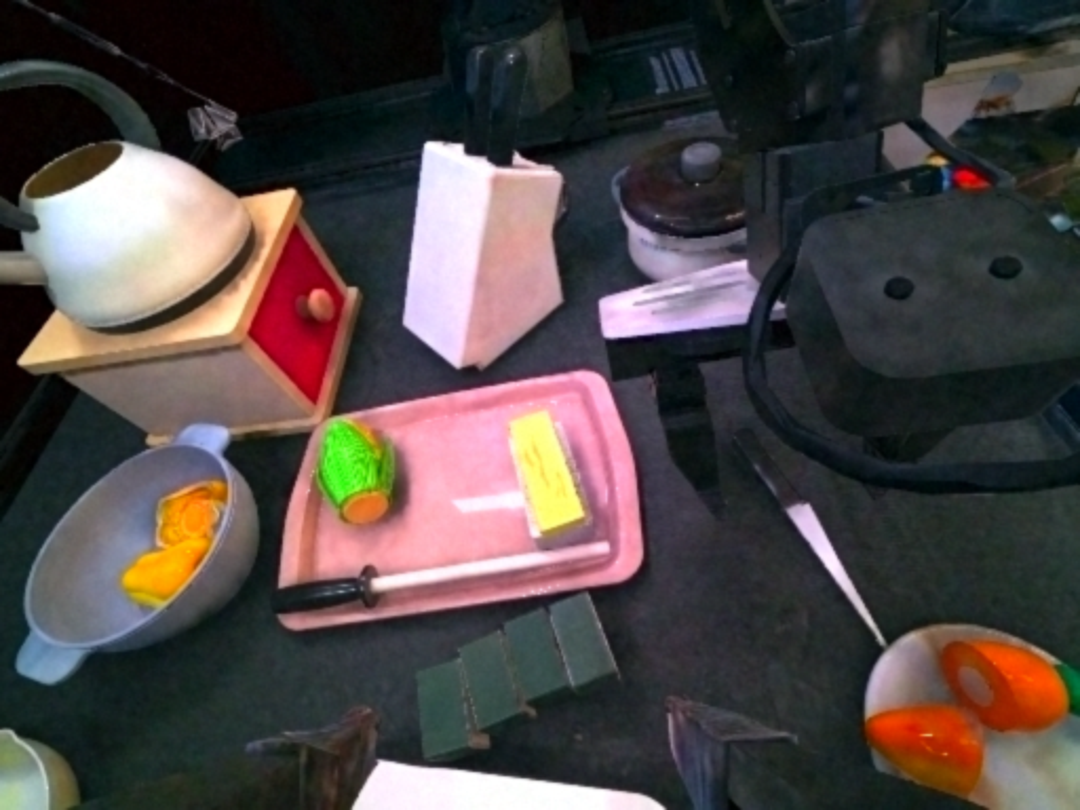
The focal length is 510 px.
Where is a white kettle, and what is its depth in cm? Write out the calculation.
Pixel: (169, 224)
Endpoints: (128, 95), (128, 335)
Span in pixels = 335 - 95 = 240 px
Real span: about 13.5 cm
Depth = focal length * real span / span in pixels = 510 * 13.5 / 240 = 28.7 cm
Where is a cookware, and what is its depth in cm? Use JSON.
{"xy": [692, 201], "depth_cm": 35.1}
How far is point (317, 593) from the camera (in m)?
0.28
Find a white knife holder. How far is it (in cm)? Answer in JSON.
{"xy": [473, 211], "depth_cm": 31.4}
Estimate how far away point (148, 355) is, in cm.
31.0
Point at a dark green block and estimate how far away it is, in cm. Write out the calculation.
Pixel: (524, 640)
Endpoints: (521, 614), (554, 706)
Span in pixels = sqrt((554 - 521)^2 + (706 - 614)^2) = 98 px
Real span: about 4.7 cm
Depth = focal length * real span / span in pixels = 510 * 4.7 / 98 = 24.5 cm
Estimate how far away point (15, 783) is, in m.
0.28
